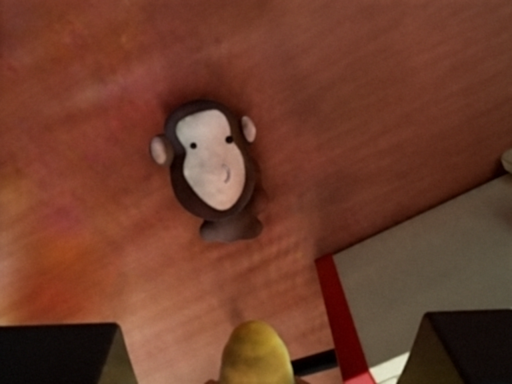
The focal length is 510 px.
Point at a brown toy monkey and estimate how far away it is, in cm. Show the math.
Position in the image: (198, 153)
Opposite edges: (180, 104), (259, 235)
Apparent span = √((259 − 180)² + (235 − 104)²) = 153 px
True span ≈ 6.2 cm
Depth = focal length × true span / apparent span = 510 × 6.2 / 153 = 20.7 cm
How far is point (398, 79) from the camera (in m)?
0.214
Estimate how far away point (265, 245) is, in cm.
23.8
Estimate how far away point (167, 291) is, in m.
0.246
